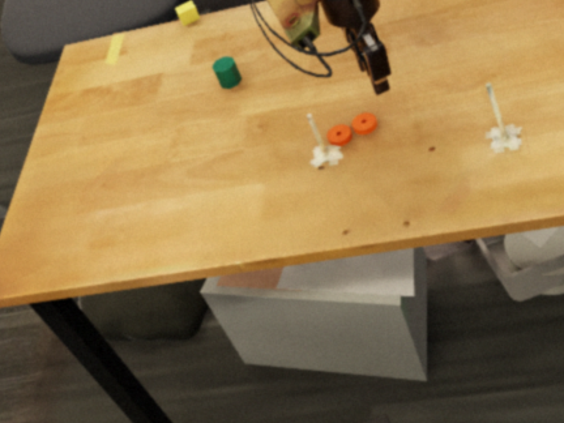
Query: Can you tell how far pixel <248, 110> is from the camera?
A. 0.3 meters B. 1.4 meters C. 0.7 meters
Result: B. 1.4 meters
Query: Can you tell how far the peg stand at <504, 133> is from the camera?
A. 1.2 meters B. 1.9 meters
Result: A. 1.2 meters
Query: Can you tell how far pixel <264, 193> is from the camera?
A. 2.3 meters B. 1.3 meters
Result: B. 1.3 meters
Query: Can you tell how far the green block at <229, 69> is from the camera?
A. 3.0 meters B. 1.4 meters C. 6.1 meters D. 12.8 meters
Result: B. 1.4 meters
